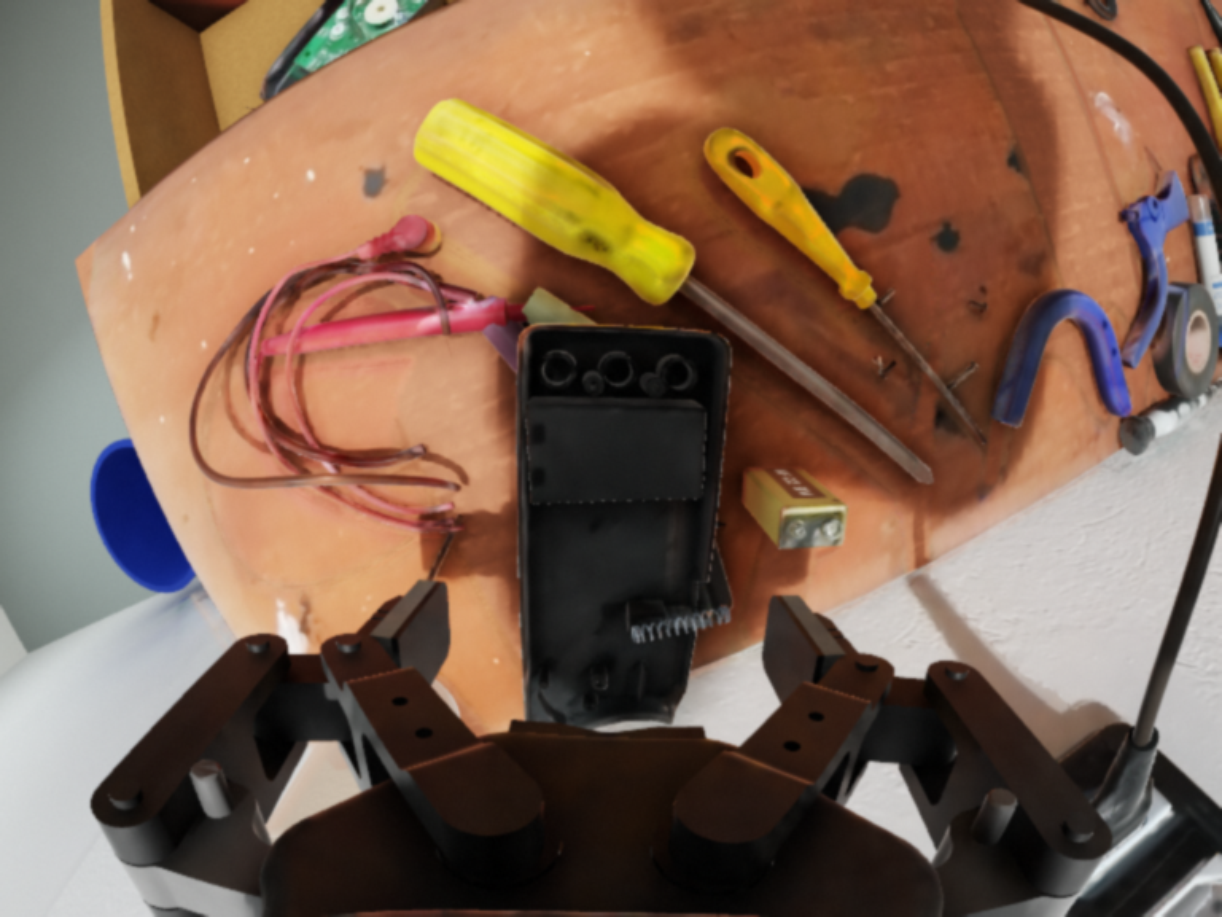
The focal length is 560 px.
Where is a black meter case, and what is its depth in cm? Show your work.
Position in the image: (591, 545)
Opposite edges: (517, 524), (715, 531)
Apparent span = √((715 - 517)² + (531 - 524)²) = 198 px
Real span ≈ 6.9 cm
Depth = focal length · real span / apparent span = 560 · 6.9 / 198 = 19.5 cm
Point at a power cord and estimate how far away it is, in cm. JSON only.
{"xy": [1155, 696], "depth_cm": 7.4}
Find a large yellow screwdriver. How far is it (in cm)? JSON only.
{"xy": [557, 217], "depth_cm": 16.6}
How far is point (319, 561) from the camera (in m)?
0.222
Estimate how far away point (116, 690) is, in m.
0.492
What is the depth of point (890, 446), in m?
0.212
